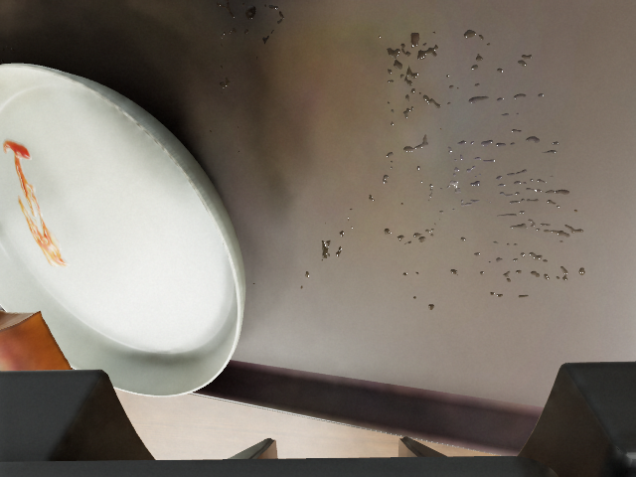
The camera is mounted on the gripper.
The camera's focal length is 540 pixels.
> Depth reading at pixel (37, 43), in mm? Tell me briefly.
245 millimeters, roughly.
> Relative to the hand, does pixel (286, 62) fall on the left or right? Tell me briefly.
Left, I think.
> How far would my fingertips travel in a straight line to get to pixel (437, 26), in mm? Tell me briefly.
roughly 135 millimeters
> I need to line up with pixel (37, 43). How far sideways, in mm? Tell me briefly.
Probably 135 millimeters to the left.
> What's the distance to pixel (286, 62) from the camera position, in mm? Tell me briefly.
About 202 millimeters.
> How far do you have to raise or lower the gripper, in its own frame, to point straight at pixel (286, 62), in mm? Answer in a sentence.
Pixel (286, 62) is 89 millimeters up.
